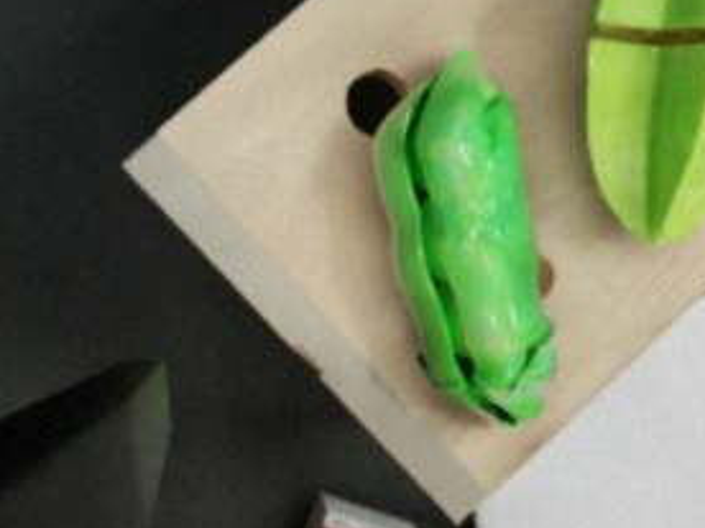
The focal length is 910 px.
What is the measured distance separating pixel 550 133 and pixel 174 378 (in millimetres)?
185

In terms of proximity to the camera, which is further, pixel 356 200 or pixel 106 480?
pixel 356 200

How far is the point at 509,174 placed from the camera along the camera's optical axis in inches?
7.85

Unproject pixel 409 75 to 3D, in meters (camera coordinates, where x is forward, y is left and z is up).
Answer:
(0.226, -0.014, 0.047)

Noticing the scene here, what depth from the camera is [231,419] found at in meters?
0.355

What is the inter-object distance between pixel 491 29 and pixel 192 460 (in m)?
0.208

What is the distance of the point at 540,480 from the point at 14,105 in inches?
9.84

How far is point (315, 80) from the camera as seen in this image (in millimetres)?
222

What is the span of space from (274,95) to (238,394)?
164 millimetres

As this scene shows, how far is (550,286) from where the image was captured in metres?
0.236

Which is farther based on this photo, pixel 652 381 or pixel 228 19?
pixel 652 381

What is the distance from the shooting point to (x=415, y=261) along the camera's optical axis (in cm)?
20.5

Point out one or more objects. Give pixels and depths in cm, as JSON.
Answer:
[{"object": "green toy food", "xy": [688, 139], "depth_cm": 19.7}]

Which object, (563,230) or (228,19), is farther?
(228,19)

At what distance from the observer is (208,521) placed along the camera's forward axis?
356 millimetres

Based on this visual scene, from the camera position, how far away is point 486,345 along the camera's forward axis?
20.4 cm

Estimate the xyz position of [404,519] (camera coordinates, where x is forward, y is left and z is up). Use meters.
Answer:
(0.368, -0.022, -0.105)

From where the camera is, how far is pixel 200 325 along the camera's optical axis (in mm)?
351
